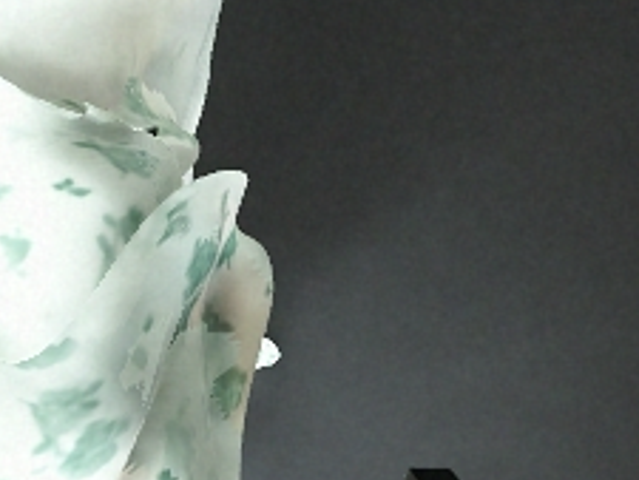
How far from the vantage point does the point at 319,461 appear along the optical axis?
362 mm

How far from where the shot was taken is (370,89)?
374 mm

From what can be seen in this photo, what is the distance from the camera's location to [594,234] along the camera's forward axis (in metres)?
0.390

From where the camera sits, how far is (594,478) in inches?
15.18

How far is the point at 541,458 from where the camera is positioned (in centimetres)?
38.1

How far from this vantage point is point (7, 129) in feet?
0.499

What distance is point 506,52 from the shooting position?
386 mm

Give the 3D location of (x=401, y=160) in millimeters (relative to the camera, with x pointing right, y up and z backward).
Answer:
(29, 30, -375)

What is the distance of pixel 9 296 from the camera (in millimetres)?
142

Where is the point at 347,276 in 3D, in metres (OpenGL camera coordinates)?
(0.009, -0.015, -0.368)

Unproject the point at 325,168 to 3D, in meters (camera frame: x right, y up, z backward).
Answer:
(0.000, 0.027, -0.368)

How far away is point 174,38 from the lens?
0.674ft
